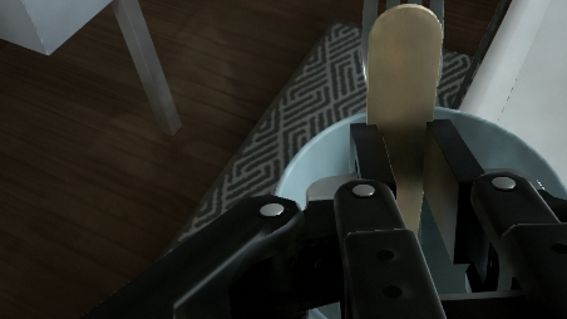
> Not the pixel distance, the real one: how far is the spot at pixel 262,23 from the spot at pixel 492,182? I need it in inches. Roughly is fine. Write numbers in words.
Seventy-two inches
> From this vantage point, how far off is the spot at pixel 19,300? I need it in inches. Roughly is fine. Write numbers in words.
Fifty-three inches
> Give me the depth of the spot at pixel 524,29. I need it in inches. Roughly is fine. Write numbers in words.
Seventeen inches
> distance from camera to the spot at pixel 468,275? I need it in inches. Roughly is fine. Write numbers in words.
Five inches
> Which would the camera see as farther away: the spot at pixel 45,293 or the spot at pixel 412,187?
The spot at pixel 45,293
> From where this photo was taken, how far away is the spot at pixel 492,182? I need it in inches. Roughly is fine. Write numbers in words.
Five inches
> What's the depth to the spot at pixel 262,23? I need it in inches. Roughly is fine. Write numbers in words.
Seventy-five inches
